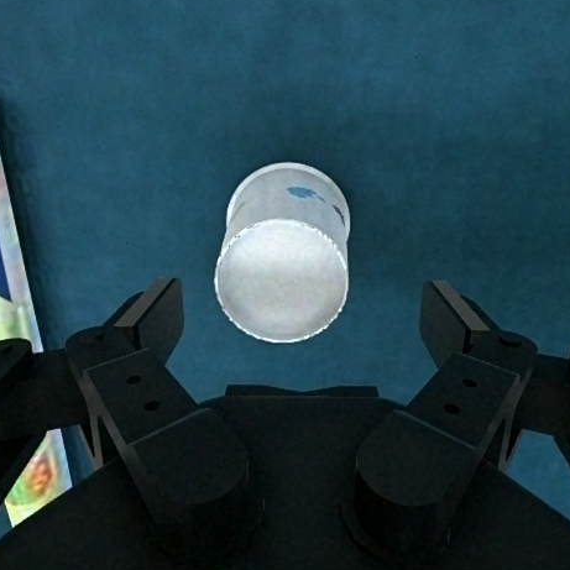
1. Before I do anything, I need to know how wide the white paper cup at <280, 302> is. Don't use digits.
forty-nine millimetres
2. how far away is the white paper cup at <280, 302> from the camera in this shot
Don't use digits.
one hundred sixty-seven millimetres
